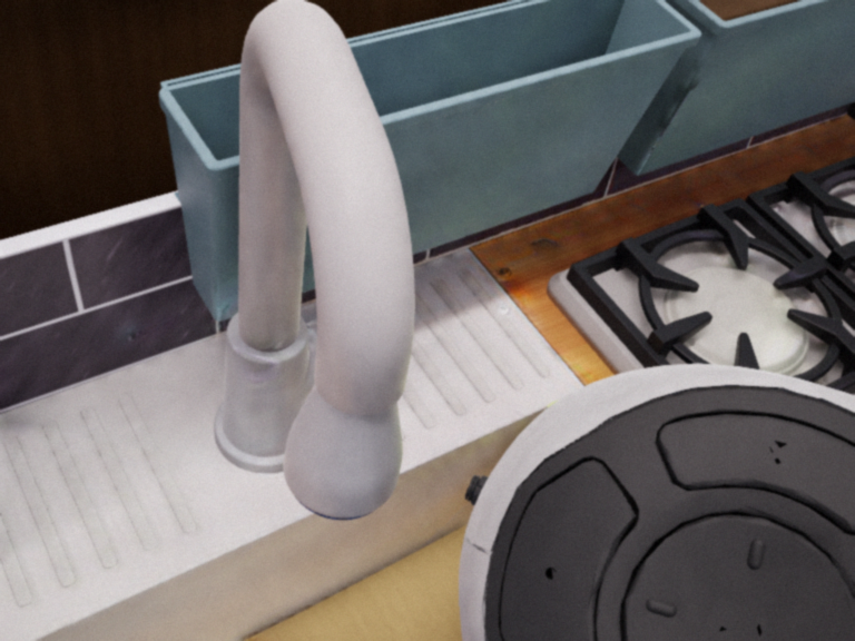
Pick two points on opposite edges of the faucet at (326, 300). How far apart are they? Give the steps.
True size: about 14.4 cm
Opposite edges: (326, 12), (326, 518)
Size in the image = 518 - 12 = 506 px
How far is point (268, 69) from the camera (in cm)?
27.8
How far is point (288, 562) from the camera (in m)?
0.479
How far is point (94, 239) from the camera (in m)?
0.425
